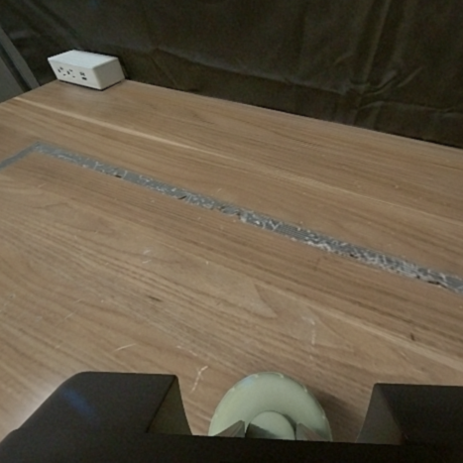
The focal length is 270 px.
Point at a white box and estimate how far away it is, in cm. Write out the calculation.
Pixel: (108, 70)
Edge pixels: (82, 87), (89, 52)
Size in the image = √((89 − 82)² + (87 − 52)²) = 36 px
Real size ≈ 8.2 cm
Distance = focal length × real size ÷ size in the image = 270 × 8.2 ÷ 36 = 61.5 cm
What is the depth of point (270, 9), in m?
0.394
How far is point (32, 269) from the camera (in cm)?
28.8
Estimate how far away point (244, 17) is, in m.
0.417
